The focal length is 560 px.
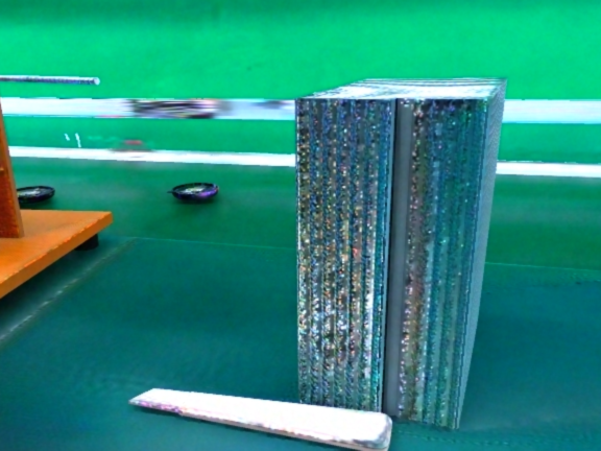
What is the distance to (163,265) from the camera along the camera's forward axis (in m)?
0.36

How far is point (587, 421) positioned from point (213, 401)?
141 millimetres

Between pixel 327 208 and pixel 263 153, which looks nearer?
pixel 327 208

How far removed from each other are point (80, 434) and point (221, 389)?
0.06 metres

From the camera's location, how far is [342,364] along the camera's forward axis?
21.1cm

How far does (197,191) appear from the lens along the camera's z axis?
508mm

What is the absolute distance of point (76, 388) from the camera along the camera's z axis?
0.23 metres

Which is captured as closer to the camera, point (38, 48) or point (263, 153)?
point (263, 153)

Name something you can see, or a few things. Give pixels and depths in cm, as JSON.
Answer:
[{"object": "rod", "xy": [47, 79], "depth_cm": 25.6}, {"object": "finned block", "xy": [407, 168], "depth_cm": 18.3}, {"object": "white rail", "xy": [119, 109], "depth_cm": 68.3}]

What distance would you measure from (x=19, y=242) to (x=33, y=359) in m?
0.11

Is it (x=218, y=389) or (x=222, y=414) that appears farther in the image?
(x=218, y=389)

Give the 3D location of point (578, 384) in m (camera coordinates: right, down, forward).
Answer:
(0.114, 0.065, 0.235)

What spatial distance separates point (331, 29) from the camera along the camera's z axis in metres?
0.65

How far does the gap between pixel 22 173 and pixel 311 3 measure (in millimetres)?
380

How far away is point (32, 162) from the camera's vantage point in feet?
2.26

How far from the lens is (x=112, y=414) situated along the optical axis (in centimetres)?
21.8

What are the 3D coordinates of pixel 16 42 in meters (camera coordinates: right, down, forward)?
(-0.383, -0.247, 0.752)

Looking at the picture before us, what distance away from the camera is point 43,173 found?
2.055 feet
